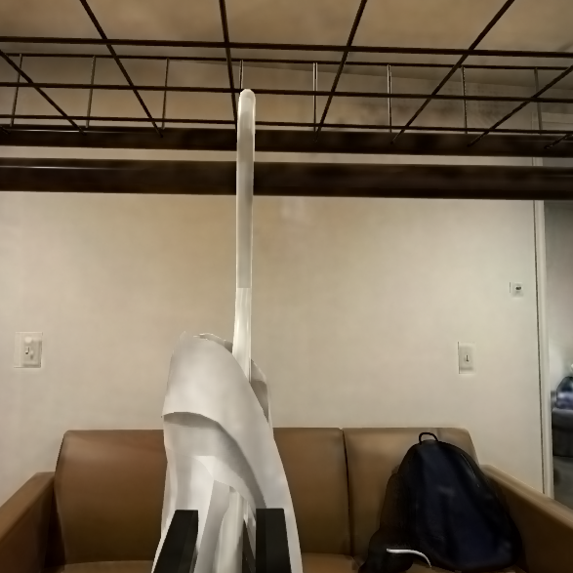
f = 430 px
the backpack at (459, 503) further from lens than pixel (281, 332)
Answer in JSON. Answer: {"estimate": false}
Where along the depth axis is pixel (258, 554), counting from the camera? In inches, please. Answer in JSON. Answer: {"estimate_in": 3.7}
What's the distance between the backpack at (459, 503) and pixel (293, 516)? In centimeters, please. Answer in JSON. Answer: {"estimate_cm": 179.6}
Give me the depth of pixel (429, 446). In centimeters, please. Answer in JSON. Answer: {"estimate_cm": 179.4}
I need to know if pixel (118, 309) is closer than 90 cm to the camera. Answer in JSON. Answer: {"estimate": false}
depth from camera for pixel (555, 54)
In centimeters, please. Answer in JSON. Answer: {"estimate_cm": 20.3}
